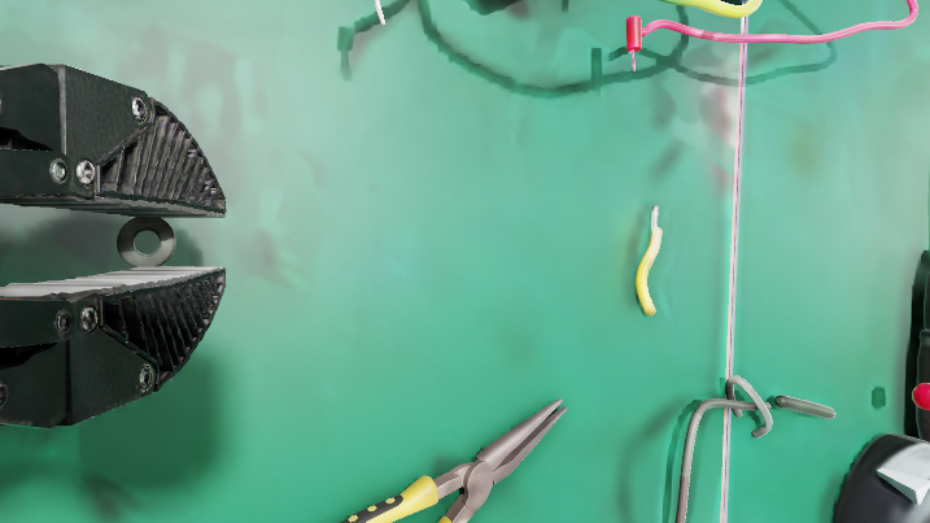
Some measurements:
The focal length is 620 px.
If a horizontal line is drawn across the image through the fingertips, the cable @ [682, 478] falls below it.
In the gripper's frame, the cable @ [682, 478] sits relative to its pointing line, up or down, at 13.9 centimeters down.
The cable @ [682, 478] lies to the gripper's right.
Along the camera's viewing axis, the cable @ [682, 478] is 36.0 centimeters out.
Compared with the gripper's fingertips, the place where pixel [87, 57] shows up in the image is higher.
